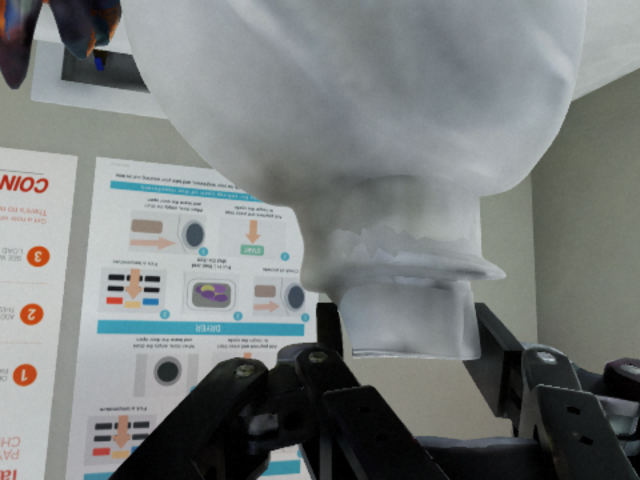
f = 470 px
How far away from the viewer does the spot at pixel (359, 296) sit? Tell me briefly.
The depth of the spot at pixel (359, 296) is 148 mm.
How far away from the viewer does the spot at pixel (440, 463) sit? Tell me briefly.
The depth of the spot at pixel (440, 463) is 88 mm.
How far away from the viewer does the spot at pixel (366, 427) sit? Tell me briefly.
The depth of the spot at pixel (366, 427) is 87 mm.
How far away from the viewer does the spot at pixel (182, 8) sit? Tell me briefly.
The depth of the spot at pixel (182, 8) is 115 mm.
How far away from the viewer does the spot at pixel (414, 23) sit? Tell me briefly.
The depth of the spot at pixel (414, 23) is 128 mm.
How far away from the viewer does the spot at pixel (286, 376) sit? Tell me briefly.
The depth of the spot at pixel (286, 376) is 121 mm.
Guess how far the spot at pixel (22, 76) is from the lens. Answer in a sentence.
From the lens, the spot at pixel (22, 76) is about 429 mm away.
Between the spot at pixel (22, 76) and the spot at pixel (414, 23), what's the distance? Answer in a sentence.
A string stretched from the spot at pixel (22, 76) to the spot at pixel (414, 23) would measure 439 mm.
